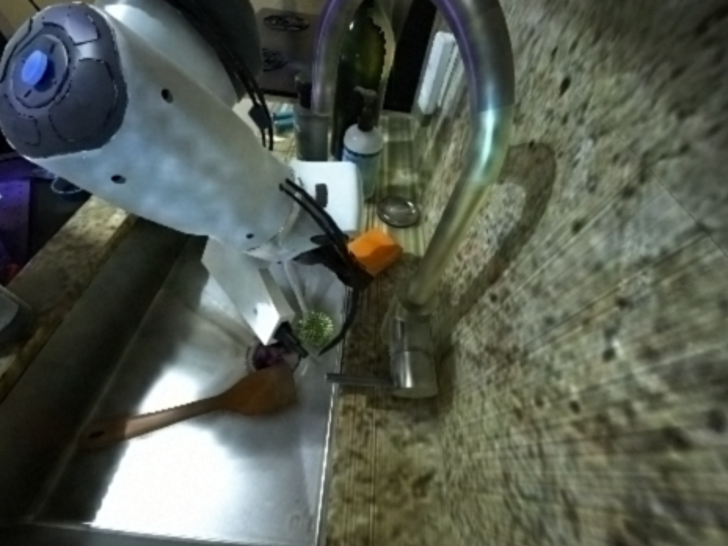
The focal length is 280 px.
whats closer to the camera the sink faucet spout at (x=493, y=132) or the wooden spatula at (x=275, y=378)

sink faucet spout

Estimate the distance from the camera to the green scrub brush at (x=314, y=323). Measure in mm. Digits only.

529

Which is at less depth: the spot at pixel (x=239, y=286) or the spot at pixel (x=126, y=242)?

spot at pixel (x=239, y=286)

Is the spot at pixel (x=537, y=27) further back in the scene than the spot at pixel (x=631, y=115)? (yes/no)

yes

